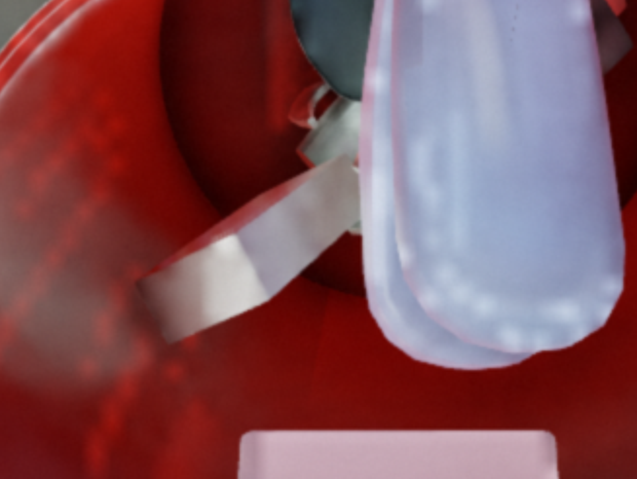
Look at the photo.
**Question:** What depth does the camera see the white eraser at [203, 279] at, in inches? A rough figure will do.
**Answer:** 7 inches.

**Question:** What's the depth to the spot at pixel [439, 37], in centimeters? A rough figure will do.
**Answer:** 15 centimeters.

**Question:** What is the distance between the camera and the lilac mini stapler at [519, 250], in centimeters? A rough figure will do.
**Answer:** 15 centimeters.

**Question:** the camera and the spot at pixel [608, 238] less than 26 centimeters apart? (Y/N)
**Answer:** Y.

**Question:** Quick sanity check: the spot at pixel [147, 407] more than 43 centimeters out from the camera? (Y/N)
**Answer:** N.

